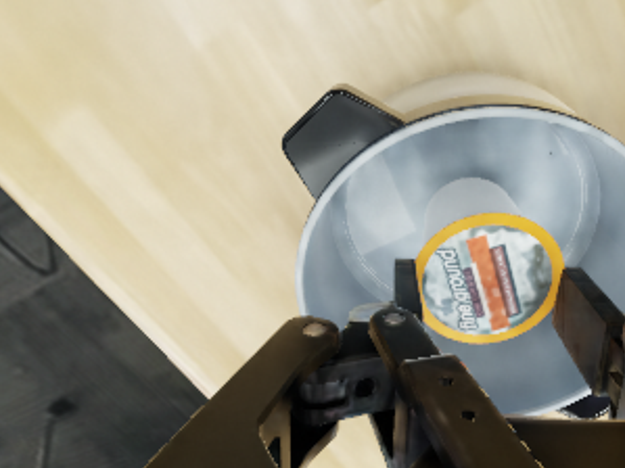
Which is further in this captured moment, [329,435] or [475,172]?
[475,172]

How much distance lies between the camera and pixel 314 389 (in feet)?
0.379

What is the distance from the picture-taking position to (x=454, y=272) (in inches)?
6.07

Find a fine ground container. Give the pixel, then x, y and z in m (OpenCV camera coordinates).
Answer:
(481, 249), at (0.054, 0.004, 0.148)

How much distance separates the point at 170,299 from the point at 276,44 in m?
0.139

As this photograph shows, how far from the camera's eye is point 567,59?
16.9 centimetres

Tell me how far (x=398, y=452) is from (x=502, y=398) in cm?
10.8

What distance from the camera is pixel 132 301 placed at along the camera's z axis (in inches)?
10.35

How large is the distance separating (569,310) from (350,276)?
98 mm

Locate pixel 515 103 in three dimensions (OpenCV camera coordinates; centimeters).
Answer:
(5.8, -3.7, 12.8)

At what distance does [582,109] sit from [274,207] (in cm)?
13.6

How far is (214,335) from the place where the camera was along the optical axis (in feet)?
0.876

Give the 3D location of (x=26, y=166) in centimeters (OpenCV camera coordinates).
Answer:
(-12.2, -3.2, 23.1)

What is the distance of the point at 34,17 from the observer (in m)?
0.196

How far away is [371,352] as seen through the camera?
0.115 meters

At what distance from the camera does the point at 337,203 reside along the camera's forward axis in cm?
21.1
